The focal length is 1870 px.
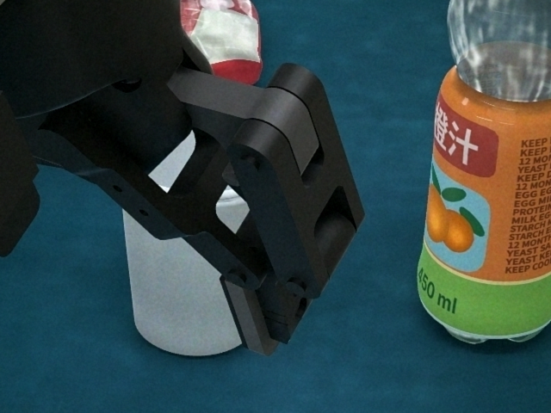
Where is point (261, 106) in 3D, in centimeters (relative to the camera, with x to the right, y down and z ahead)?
(-0.3, -2.2, 41.0)

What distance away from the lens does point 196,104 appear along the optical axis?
41.7cm

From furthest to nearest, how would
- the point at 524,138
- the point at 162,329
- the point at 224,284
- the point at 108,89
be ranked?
the point at 162,329 > the point at 524,138 > the point at 224,284 > the point at 108,89

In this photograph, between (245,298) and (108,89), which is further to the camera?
(245,298)

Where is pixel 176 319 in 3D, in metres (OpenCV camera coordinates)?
(-0.042, 0.048, 0.790)

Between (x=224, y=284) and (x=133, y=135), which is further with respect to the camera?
(x=224, y=284)

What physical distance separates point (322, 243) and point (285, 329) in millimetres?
45

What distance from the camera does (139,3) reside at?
1.300ft

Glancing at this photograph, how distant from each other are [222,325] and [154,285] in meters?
0.035

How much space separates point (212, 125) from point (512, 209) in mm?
366

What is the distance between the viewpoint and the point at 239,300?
18.59 inches

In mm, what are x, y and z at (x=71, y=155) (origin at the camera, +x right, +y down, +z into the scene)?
(-47, -12, 432)

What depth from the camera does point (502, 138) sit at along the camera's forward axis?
0.749 metres

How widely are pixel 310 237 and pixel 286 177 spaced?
24 mm

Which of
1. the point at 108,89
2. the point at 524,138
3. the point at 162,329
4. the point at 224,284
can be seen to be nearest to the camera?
the point at 108,89

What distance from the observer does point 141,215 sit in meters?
0.445

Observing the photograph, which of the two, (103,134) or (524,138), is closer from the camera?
(103,134)

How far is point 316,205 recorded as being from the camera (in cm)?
42.9

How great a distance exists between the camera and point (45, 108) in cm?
40.0

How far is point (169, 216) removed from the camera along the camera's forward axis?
441 millimetres

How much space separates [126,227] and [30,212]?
250mm

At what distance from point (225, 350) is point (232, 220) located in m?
0.074

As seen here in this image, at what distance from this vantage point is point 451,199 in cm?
77.8
